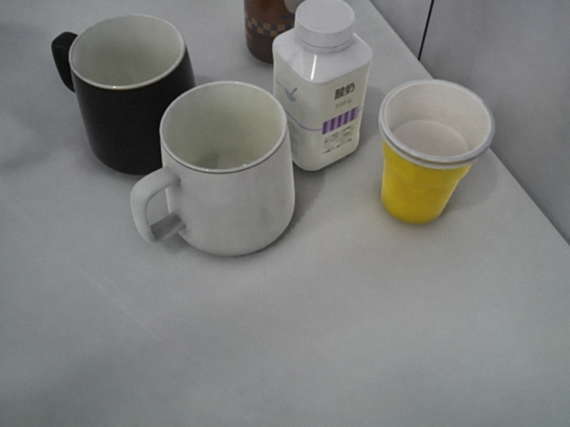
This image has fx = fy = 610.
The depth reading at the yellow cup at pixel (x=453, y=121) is 434 mm.
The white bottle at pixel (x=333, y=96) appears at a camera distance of 425 mm.
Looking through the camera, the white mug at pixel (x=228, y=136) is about 462 mm away.
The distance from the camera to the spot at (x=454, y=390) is 383 mm.
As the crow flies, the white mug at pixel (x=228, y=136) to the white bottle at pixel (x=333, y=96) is 88 mm.
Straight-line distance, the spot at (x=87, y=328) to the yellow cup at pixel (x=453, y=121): 289 mm.
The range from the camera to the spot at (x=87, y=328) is 403 mm.
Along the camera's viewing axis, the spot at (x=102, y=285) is 422 mm out.
